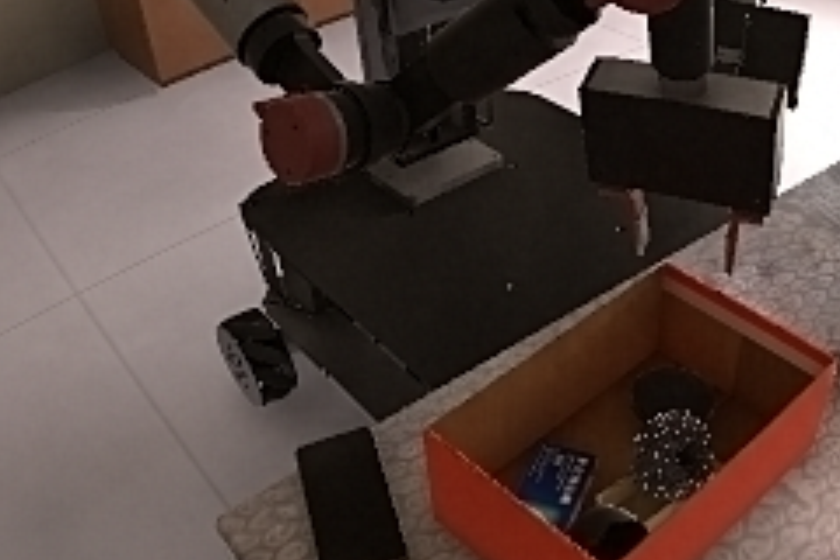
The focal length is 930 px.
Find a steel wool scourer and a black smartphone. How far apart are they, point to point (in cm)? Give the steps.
Steel wool scourer: pixel (677, 442), depth ≈ 72.3 cm
Black smartphone: pixel (358, 519), depth ≈ 76.5 cm
Offset in the image plane ≈ 26.3 cm
Depth offset = 76.5 − 72.3 = 4.2 cm
Total distance = √(offset in the image plane² + depth offset²) = √(26.3² + 4.2²) = 26.6 cm
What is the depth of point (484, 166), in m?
1.311
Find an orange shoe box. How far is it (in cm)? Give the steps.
Pixel: (600, 376)
Edge pixels: (546, 346), (724, 532)
Apparent size = √((724 − 546)² + (532 − 346)²) = 257 px
Actual size ≈ 20.8 cm
Distance from the camera = focal length × actual size ÷ apparent size = 930 × 20.8 ÷ 257 = 75.3 cm
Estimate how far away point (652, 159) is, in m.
0.630
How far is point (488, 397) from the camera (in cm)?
72.8
